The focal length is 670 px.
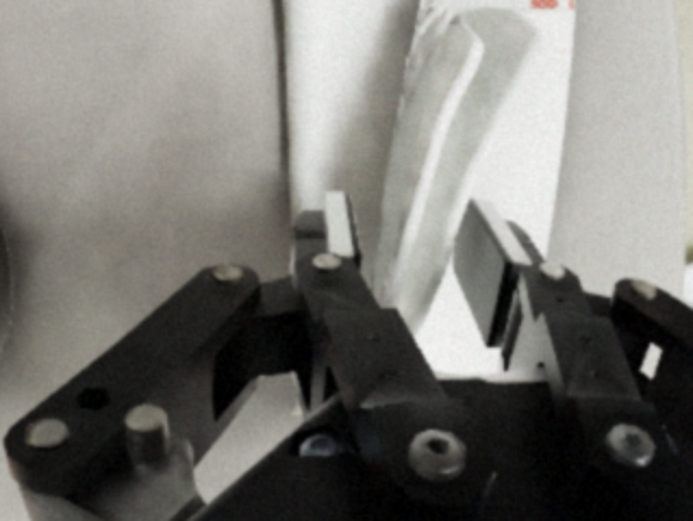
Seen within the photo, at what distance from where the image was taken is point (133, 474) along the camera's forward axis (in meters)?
0.08

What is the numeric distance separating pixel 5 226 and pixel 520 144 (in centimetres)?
15.5

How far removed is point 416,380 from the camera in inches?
3.50

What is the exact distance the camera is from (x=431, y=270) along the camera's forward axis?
15.6 centimetres

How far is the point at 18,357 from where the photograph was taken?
0.19m

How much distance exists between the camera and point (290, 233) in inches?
7.85

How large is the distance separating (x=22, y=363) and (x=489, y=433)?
6.35 inches

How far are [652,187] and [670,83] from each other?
39 millimetres

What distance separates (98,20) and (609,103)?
16.4cm

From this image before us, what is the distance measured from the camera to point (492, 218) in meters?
0.15

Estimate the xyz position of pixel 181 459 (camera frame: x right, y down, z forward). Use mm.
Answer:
(-22, 27, 86)

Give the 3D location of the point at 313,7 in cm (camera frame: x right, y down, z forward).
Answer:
(-0.8, -6.7, 16.7)

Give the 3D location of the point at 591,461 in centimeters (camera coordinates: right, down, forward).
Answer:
(3.0, 2.4, 7.4)

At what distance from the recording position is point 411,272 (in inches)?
6.69

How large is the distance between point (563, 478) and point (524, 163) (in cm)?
13.4

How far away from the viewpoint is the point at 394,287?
0.16m

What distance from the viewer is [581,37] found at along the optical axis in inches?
7.83
